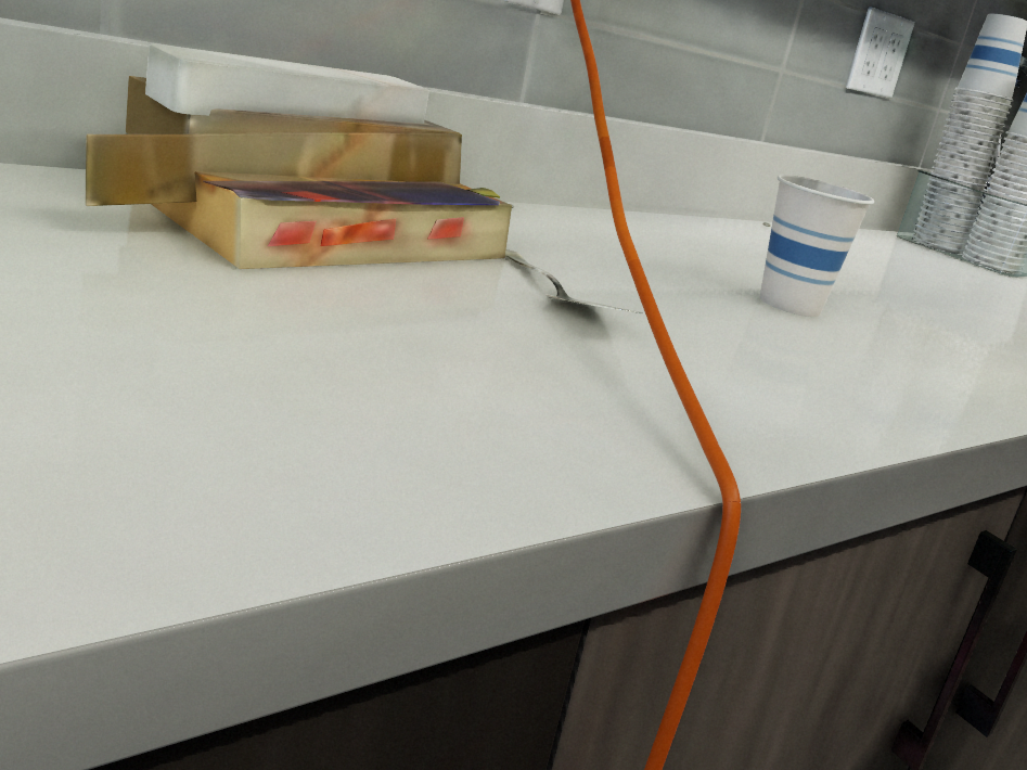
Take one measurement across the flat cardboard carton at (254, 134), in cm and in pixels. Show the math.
Real span ≈ 28.6 cm
Edges: (85, 142), (444, 127)
Apparent span = √((444 − 85)² + (142 − 127)²) = 359 px
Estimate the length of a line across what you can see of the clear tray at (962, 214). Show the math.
Real span ≈ 10.7 cm
Edges: (967, 262), (989, 194)
Apparent span = √((989 − 967)² + (262 − 194)²) = 71 px
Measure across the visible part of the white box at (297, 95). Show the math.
Real span ≈ 22.4 cm
Edges: (146, 75), (425, 112)
Apparent span = √((425 − 146)² + (112 − 75)²) = 281 px
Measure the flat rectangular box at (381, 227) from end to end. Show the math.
Real span ≈ 25.7 cm
Edges: (169, 217), (508, 233)
Apparent span = √((508 − 169)² + (233 − 217)²) = 339 px
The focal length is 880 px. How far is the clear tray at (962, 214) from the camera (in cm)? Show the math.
Distance = focal length × real span / apparent span = 880 × 10.7 / 71 = 132.6 cm
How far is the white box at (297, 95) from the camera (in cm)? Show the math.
Distance = focal length × real span / apparent span = 880 × 22.4 / 281 = 70.1 cm
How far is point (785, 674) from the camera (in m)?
0.57
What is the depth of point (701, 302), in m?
0.78
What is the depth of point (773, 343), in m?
0.72
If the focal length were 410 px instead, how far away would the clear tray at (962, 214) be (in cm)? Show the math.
Distance = focal length × real span / apparent span = 410 × 10.7 / 71 = 61.8 cm
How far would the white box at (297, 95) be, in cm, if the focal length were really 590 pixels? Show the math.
Distance = focal length × real span / apparent span = 590 × 22.4 / 281 = 47.0 cm
